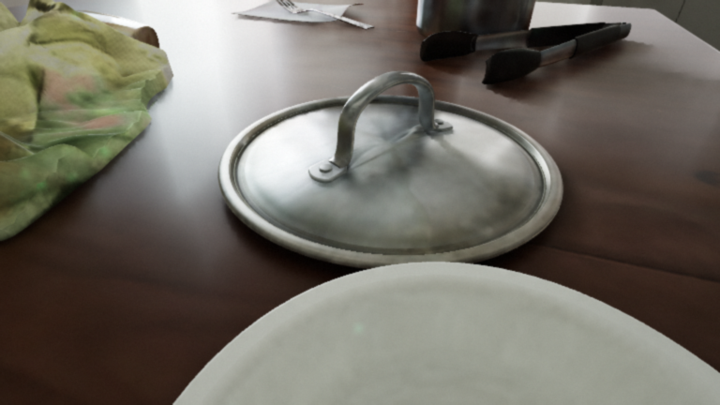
**Question:** From where this photo was taken, how far away is the metal utensil seen at x=293, y=8?
(A) 0.31 meters (B) 0.64 meters (C) 1.29 meters
**Answer:** (B) 0.64 meters

**Question:** Answer this for the image: point x=110, y=396 closer to the camera than the silver pot lid seen at x=386, y=148?
(A) No (B) Yes
**Answer:** (B) Yes

**Question:** What is the distance between the camera and point x=481, y=300?
(A) 0.18 meters (B) 0.12 meters (C) 0.43 meters (D) 0.28 meters
**Answer:** (B) 0.12 meters

**Question:** Report the depth value at point x=229, y=281.
(A) 0.16 meters (B) 0.10 meters
**Answer:** (A) 0.16 meters

